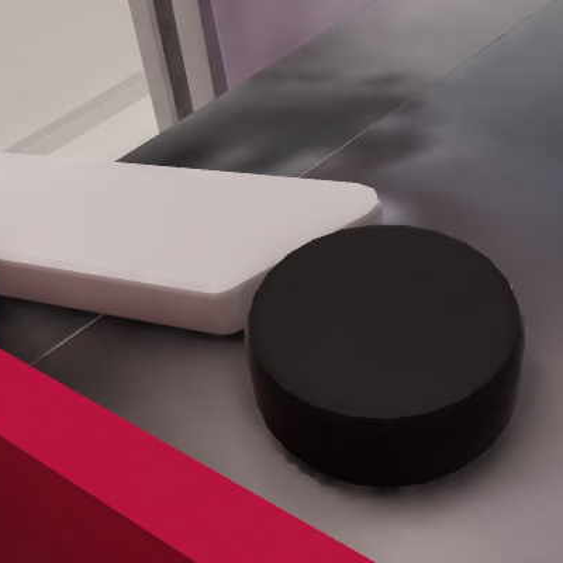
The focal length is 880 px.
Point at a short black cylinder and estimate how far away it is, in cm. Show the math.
Location: (414, 391)
Opposite edges: (246, 356), (523, 356)
Apparent span = 523 - 246 = 277 px
Physical span ≈ 4.3 cm
Depth = focal length × physical span / apparent span = 880 × 4.3 / 277 = 13.7 cm
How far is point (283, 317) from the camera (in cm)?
14.6
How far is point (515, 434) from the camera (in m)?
0.147
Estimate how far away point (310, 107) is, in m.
0.226
